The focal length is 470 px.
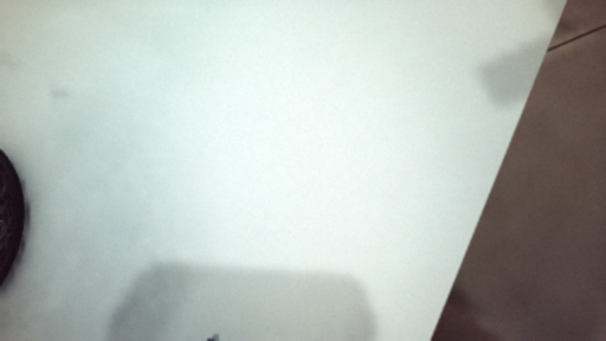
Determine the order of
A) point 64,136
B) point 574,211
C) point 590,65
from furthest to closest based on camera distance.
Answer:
point 590,65, point 574,211, point 64,136

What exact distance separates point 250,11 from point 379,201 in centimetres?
9.4

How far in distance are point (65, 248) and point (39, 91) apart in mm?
63

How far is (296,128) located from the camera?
0.574 feet

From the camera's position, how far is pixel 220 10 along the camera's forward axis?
7.57 inches

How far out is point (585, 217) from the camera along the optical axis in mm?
921

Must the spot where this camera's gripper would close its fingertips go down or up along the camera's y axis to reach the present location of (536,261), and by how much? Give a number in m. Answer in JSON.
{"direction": "down", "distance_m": 0.130}

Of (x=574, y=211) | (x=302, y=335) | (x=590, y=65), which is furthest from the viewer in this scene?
(x=590, y=65)

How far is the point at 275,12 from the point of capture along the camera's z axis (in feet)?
0.629

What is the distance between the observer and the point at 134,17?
192 millimetres

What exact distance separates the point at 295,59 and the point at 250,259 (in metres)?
0.079

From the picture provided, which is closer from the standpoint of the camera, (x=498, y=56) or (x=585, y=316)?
(x=498, y=56)

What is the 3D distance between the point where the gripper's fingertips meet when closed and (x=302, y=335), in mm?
49

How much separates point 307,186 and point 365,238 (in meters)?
0.027

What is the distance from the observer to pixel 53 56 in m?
0.186

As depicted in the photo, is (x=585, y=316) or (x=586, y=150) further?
(x=586, y=150)

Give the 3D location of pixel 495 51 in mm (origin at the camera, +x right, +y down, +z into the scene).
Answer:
(76, -47, 185)

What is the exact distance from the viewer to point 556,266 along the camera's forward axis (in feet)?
2.921

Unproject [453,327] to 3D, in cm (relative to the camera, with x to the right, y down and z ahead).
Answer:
(27.5, 28.5, 85.7)

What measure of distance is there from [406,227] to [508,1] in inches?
4.15

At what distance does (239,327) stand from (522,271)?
866 millimetres

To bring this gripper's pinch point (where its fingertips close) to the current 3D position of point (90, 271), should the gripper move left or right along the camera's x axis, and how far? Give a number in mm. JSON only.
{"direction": "left", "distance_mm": 63}

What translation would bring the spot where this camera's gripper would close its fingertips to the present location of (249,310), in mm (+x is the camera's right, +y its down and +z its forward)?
(-9, 4, 50)

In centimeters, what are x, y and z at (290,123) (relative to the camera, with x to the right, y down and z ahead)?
(-0.5, -1.7, 17.6)

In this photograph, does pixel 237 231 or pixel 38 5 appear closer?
pixel 237 231

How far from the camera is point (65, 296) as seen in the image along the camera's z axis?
0.156 metres

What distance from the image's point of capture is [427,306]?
154 millimetres
